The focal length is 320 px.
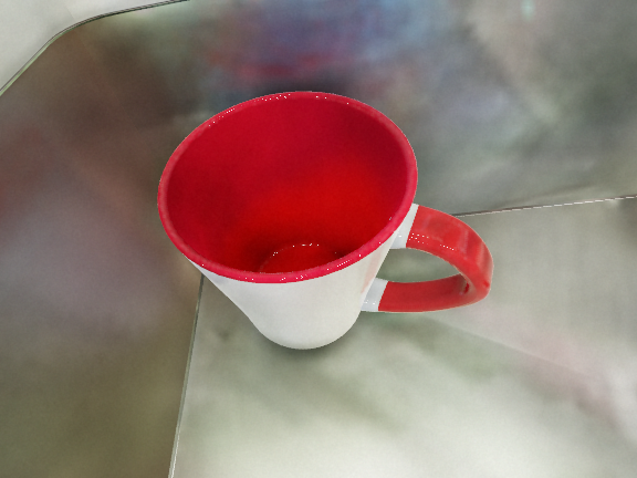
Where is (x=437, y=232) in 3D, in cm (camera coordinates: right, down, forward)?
(3.9, -0.2, 11.0)

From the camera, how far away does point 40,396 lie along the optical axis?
85 mm

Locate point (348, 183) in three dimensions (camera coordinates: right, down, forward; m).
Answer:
(0.014, -0.027, 0.156)

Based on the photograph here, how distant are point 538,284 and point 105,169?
0.23 m

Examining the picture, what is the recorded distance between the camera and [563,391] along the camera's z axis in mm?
167

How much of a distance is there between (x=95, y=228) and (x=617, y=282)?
26.7 cm

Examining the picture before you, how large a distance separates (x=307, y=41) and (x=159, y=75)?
0.211 ft

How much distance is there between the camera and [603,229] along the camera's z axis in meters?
0.21

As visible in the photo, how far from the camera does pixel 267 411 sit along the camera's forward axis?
161mm

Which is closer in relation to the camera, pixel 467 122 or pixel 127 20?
pixel 127 20

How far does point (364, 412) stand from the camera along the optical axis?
161 mm

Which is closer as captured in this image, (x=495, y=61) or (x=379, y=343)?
(x=495, y=61)

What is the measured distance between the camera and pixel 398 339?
0.599 ft

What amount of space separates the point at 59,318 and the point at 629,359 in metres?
0.26

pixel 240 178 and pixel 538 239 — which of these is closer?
pixel 240 178

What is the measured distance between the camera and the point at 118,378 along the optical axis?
0.12 meters

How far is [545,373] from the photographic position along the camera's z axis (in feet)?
0.56

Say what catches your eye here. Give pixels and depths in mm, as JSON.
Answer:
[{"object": "red white mug", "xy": [340, 185], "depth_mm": 161}]
